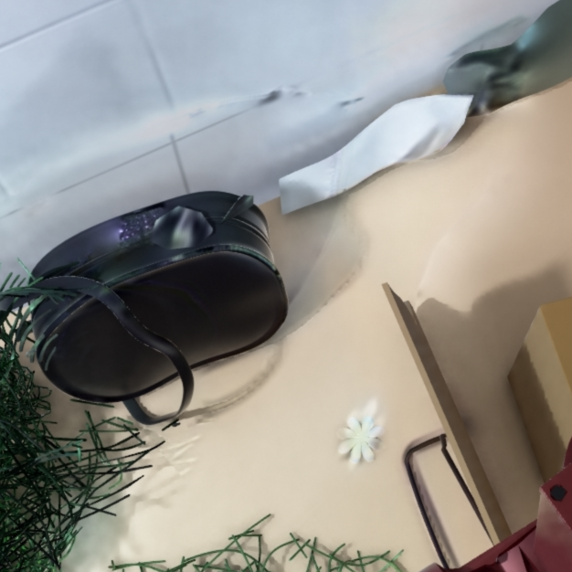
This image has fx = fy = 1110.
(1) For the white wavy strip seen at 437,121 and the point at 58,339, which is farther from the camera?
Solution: white wavy strip seen at 437,121
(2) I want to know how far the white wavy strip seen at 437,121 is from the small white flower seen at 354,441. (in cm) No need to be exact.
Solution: 29
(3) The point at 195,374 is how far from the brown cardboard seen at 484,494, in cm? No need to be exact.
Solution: 30
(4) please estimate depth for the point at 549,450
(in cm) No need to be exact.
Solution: 86
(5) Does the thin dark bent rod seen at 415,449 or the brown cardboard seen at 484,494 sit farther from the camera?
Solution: thin dark bent rod
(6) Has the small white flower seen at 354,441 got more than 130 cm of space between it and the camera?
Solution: no
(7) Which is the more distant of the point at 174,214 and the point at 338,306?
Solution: point at 338,306
